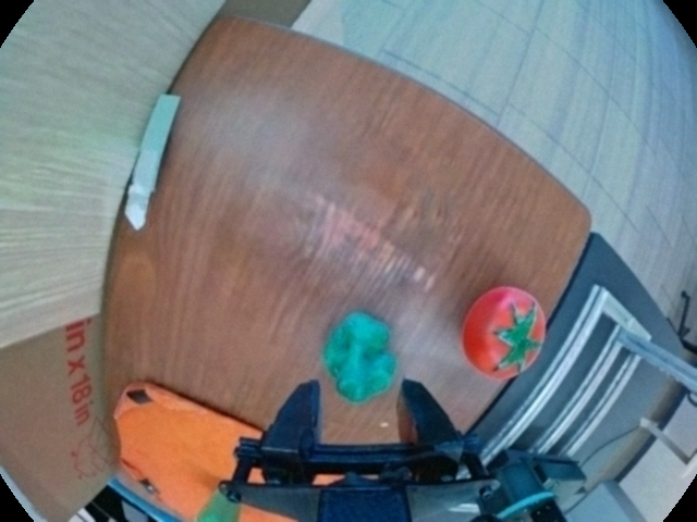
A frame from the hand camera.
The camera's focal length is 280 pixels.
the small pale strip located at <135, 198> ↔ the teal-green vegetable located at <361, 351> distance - 19.7 centimetres
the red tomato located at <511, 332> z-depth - 13.7 centimetres
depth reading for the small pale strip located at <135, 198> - 16.8 centimetres
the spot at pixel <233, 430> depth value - 20.3 centimetres
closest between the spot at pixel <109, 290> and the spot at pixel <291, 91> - The spot at pixel <291, 91>
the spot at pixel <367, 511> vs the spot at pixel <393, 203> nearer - The spot at pixel <367, 511>
